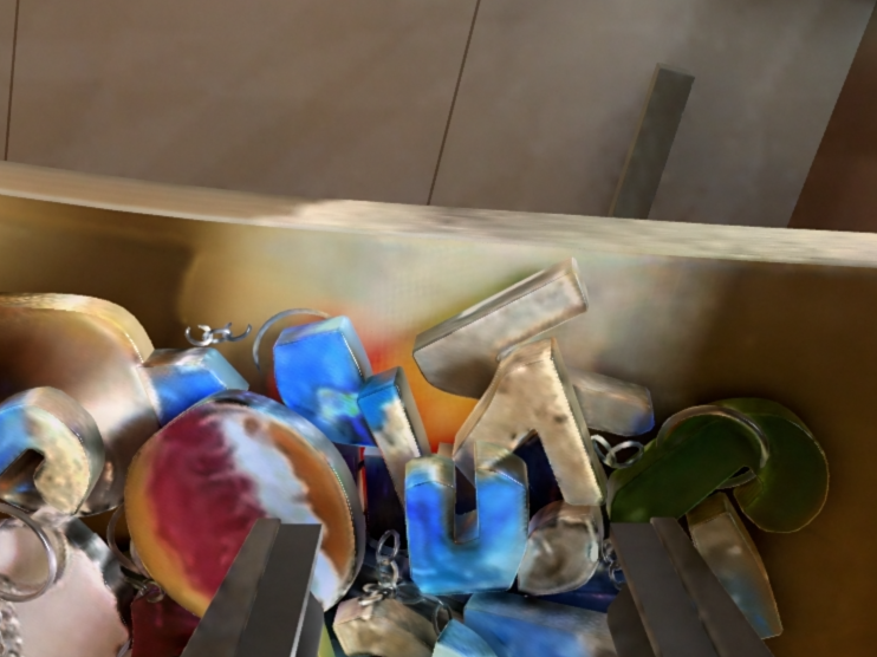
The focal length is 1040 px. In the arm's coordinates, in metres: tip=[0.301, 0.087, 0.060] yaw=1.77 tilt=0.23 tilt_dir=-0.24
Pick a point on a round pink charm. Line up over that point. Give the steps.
Round pink charm: at (23, 567)
Where the gripper would land: (473, 479)
Gap right in the picture ≈ -0.103 m
Gap up in the picture ≈ -0.030 m
Picture right, in the arm's axes = (cos(yaw), sin(yaw)) = (cos(1.77), sin(1.77)) = (-0.198, 0.980)
Picture up, in the arm's axes = (-sin(yaw), cos(yaw)) = (-0.980, -0.198)
Move = gap right × picture right + gap up × picture up = -0.103 × (-0.198, 0.980) + (-0.030) × (-0.980, -0.198) = (0.050, -0.095) m
Goal = tip + move = (0.301, 0.087) + (0.050, -0.095) = (0.351, -0.008) m
Distance to move = √(0.050² + (-0.095)²) = 0.107 m
Lined up to begin with (within 0.02 m)? 0.107 ≥ 0.02, so no
